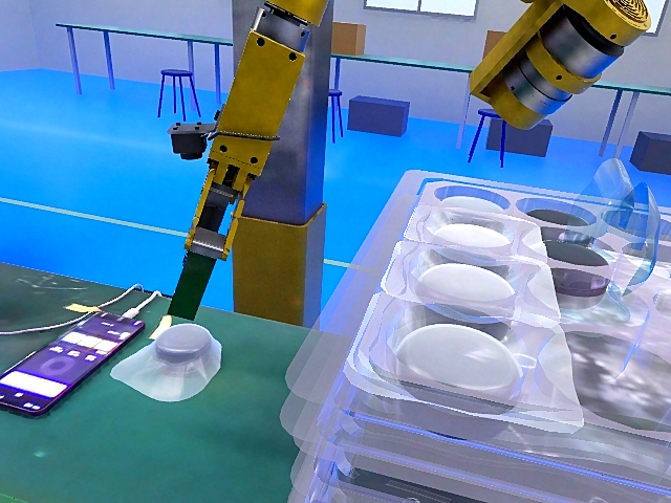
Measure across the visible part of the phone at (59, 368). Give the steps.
Physical size ≈ 15.9 cm
Edges: (3, 407), (135, 316)
Size in the image = sqrt((135 - 3)^2 + (407 - 316)^2) = 160 px
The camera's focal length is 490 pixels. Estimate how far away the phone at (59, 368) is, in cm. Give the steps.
Depth = focal length * physical size / size in the image = 490 * 15.9 / 160 = 48.7 cm
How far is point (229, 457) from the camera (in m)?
0.419
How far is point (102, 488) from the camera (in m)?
0.382
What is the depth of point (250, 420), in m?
0.459
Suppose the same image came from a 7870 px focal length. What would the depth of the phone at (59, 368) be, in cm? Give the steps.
Depth = focal length * physical size / size in the image = 7870 * 15.9 / 160 = 782.1 cm
